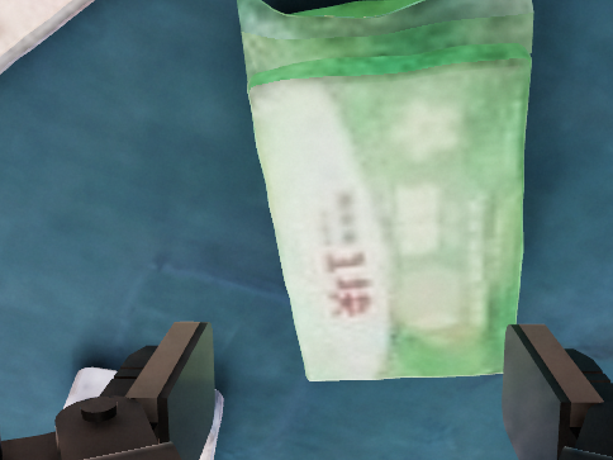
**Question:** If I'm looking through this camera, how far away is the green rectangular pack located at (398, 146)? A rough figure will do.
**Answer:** 19 centimetres.

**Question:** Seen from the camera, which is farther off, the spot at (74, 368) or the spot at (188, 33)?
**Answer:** The spot at (74, 368).

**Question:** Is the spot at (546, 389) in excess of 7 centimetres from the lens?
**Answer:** Yes.

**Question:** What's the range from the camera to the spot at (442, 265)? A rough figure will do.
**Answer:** 21 centimetres.

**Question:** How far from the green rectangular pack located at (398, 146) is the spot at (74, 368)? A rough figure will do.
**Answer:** 19 centimetres.

